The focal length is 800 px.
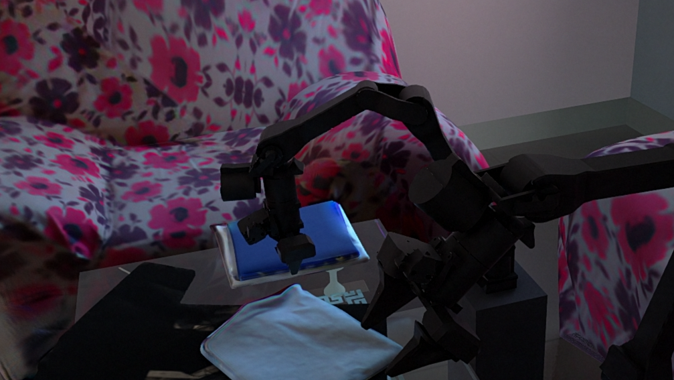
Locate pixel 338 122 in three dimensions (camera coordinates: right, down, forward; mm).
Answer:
(2, -112, 1348)

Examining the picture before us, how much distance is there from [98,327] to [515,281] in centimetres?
76.6

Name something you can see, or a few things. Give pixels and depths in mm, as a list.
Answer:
- folded white cloth (231, 265): 1594 mm

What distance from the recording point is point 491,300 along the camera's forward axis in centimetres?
145.4

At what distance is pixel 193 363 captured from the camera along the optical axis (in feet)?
4.393

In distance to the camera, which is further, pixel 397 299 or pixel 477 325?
pixel 477 325

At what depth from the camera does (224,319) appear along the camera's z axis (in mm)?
1447

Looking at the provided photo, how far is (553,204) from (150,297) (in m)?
0.925

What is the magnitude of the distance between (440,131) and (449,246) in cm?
50.1

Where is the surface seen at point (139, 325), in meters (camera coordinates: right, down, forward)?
(-0.356, 0.244, 1.448)

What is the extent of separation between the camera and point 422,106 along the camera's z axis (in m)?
1.309

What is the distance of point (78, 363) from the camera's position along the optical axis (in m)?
1.361

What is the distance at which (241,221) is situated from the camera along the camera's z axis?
144.8 cm

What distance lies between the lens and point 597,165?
87.7cm

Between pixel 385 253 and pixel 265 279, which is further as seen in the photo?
pixel 265 279

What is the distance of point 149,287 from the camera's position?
1.560 metres

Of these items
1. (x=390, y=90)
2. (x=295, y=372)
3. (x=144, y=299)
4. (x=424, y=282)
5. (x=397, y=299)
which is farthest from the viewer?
(x=144, y=299)

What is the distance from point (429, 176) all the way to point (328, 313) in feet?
2.020
